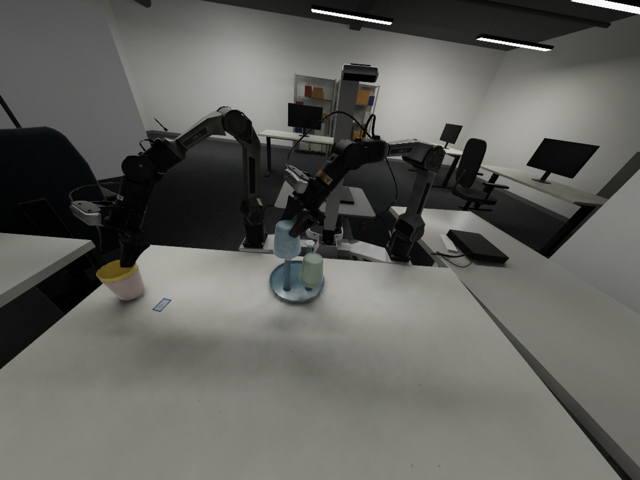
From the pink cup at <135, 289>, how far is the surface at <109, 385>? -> 22.5 cm.
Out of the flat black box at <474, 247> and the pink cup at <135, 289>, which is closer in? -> The pink cup.
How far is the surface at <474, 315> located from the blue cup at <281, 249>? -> 63.9 cm.
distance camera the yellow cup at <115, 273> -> 52.6 cm.
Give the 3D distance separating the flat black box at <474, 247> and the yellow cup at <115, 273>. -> 131.5 cm.
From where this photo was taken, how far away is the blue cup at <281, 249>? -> 49.2 cm.
